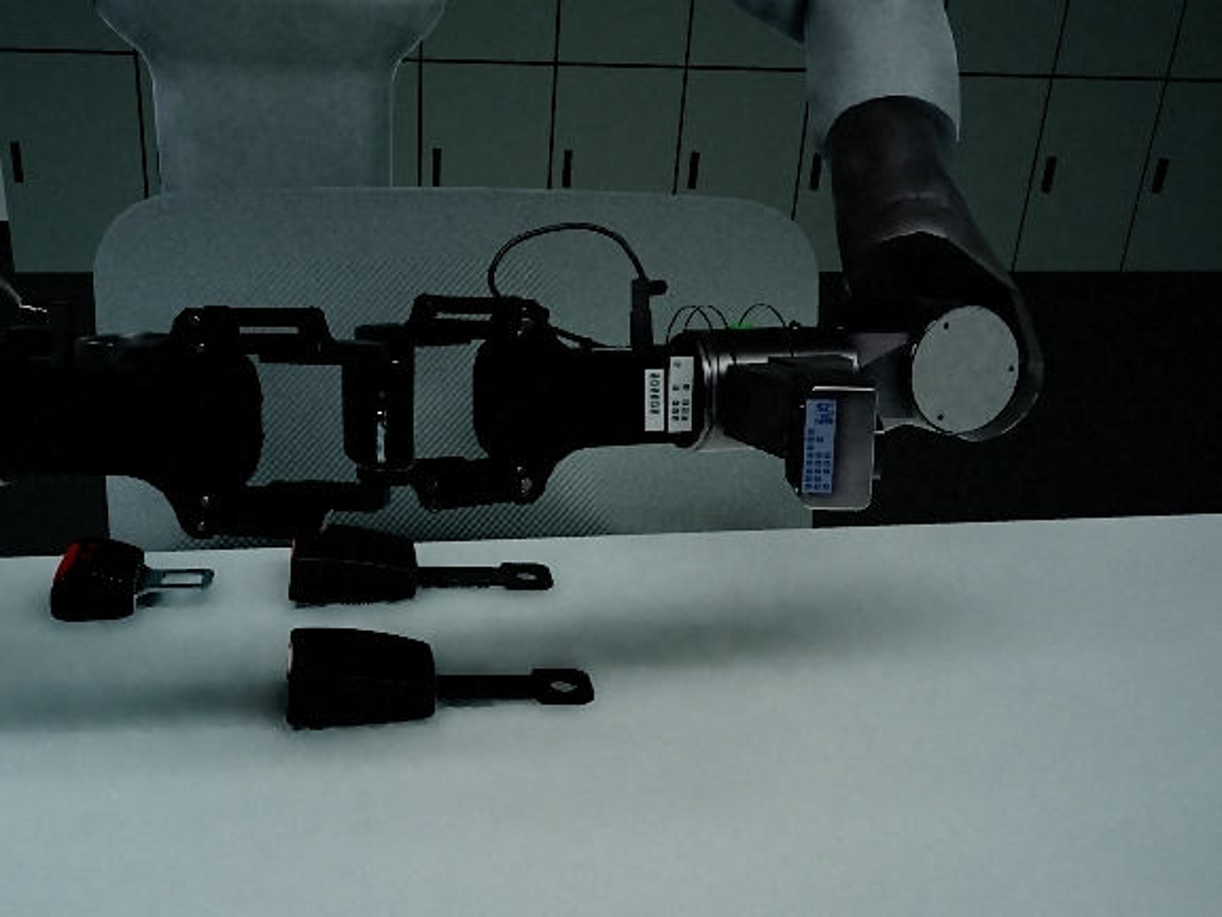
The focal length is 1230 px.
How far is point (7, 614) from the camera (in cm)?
69.5
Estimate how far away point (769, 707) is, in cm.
64.1
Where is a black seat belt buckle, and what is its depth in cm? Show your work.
Pixel: (399, 686)
Edges: (288, 678), (589, 678)
Apparent size = 589 - 288 = 301 px
Real size ~ 16.0 cm
Distance from the camera = focal length * real size / apparent size = 1230 * 16.0 / 301 = 65.4 cm
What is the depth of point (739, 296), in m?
0.848
